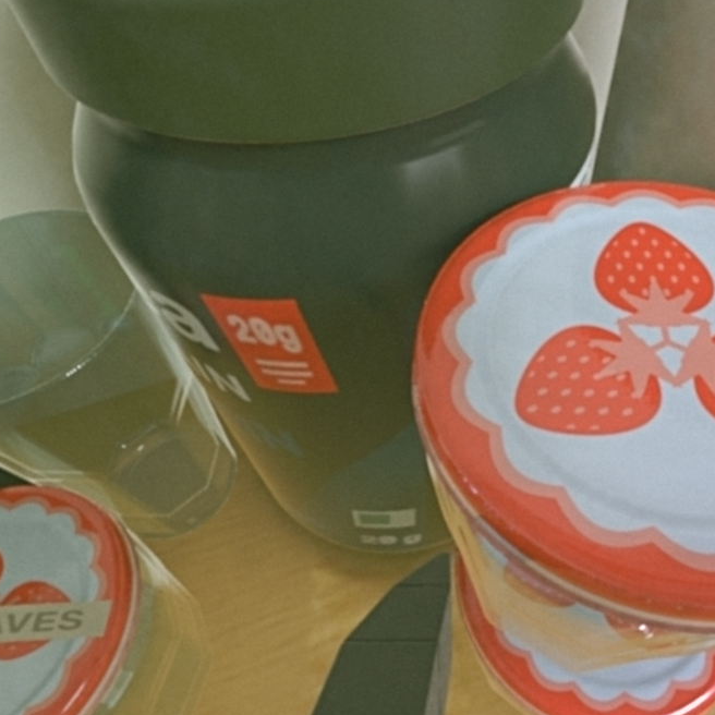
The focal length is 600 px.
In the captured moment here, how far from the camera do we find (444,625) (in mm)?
108

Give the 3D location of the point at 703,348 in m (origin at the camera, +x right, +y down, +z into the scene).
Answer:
(0.055, -0.001, 0.089)

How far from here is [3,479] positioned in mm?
253

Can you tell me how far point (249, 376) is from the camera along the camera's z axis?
158 millimetres

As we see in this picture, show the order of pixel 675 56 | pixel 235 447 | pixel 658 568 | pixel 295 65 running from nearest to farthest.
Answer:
1. pixel 658 568
2. pixel 295 65
3. pixel 675 56
4. pixel 235 447

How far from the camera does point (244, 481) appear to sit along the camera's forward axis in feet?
0.98

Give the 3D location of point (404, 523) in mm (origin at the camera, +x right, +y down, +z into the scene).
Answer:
(19, 63, 230)

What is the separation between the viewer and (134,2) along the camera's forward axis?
0.09 m

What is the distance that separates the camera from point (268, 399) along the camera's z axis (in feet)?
0.54

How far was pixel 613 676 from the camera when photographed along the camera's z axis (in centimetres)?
14.7

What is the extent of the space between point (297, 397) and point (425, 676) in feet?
0.27

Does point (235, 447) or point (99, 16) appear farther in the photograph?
point (235, 447)

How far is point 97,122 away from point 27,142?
11.0 centimetres

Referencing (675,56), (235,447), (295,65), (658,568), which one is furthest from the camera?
(235,447)

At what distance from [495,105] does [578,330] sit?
5.0cm

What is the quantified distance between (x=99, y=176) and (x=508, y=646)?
0.15 m

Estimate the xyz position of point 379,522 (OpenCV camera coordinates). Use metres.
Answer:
(0.009, 0.062, 0.229)

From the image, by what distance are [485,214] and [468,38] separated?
35 mm

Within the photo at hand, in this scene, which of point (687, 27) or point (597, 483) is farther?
point (687, 27)

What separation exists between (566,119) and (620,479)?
86 mm

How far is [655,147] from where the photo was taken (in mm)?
130

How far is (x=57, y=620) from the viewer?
17.8 cm
